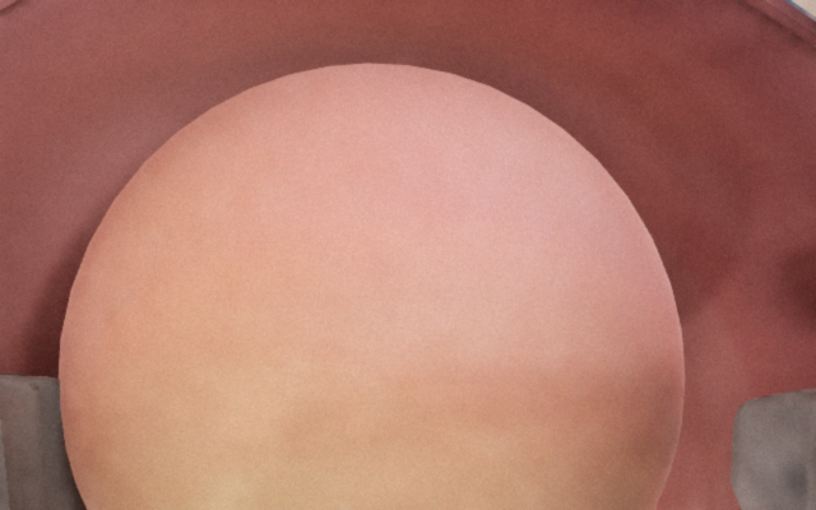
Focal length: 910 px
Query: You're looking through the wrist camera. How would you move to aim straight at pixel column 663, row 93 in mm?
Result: Right by 30 millimeters, up by 40 millimeters.
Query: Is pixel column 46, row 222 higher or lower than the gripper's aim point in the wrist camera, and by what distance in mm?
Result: Up by 23 millimeters.
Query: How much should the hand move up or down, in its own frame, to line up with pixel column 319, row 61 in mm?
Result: Up by 44 millimeters.
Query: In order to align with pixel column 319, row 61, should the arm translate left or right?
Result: Left.
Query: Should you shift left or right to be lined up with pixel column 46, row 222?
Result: Left.
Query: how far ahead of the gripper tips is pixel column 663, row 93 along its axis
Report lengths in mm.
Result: Roughly 6 millimeters.
